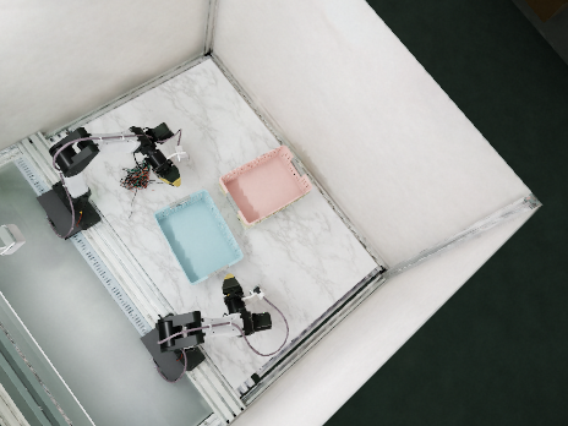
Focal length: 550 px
For my lab report, what is the width of the blue basket @ (191, 250)?
(a) 0.94 meters
(b) 0.45 meters
(c) 0.22 meters
(d) 0.11 meters

c

Is the pink basket @ (262, 198)'s width under 0.5 meters?
(a) No
(b) Yes

b

Straight-line distance, the pink basket @ (262, 198) to the blue basket @ (191, 250)?
(a) 0.56 meters
(b) 0.32 meters
(c) 0.19 meters

b

The blue basket @ (191, 250) — depth?
(a) 1.04 meters
(b) 1.99 meters
(c) 3.83 meters
(d) 7.36 meters

b

Find the depth of the pink basket @ (262, 198).
(a) 9.63 meters
(b) 4.49 meters
(c) 2.10 meters

c

